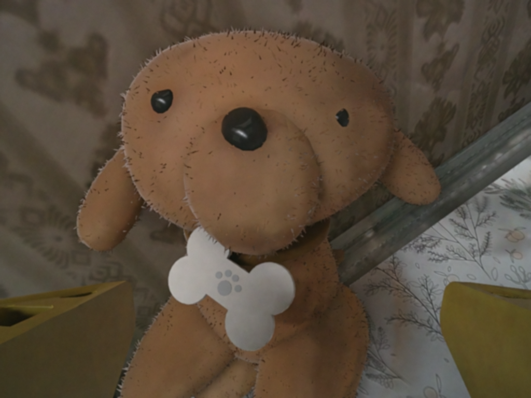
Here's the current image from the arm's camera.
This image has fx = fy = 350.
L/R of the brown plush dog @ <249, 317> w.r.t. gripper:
Left
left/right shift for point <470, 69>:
Right: 0.21 metres
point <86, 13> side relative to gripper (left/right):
Left
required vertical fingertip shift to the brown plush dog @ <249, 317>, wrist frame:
Down: 0.04 metres
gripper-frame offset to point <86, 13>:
Left: 0.10 metres, up: 0.08 metres, forward: 0.12 metres
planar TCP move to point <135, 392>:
Left: 0.08 metres, down: 0.12 metres
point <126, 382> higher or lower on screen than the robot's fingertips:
Lower
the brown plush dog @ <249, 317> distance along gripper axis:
0.05 metres
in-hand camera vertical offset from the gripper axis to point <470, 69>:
Up: 0.05 metres
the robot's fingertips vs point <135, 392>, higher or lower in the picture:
Higher
